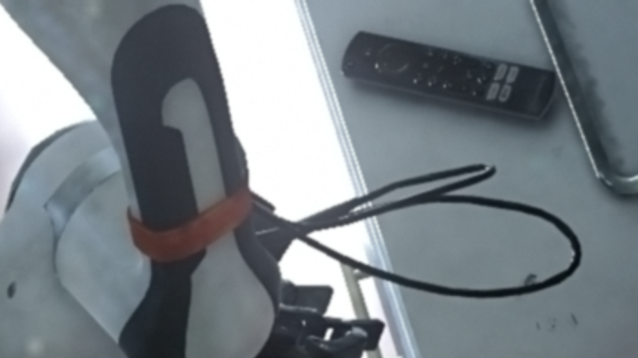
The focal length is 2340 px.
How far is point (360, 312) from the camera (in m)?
2.02
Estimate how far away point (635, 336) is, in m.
1.56
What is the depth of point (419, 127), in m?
1.66
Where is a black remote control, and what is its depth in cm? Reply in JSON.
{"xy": [484, 74], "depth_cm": 164.9}
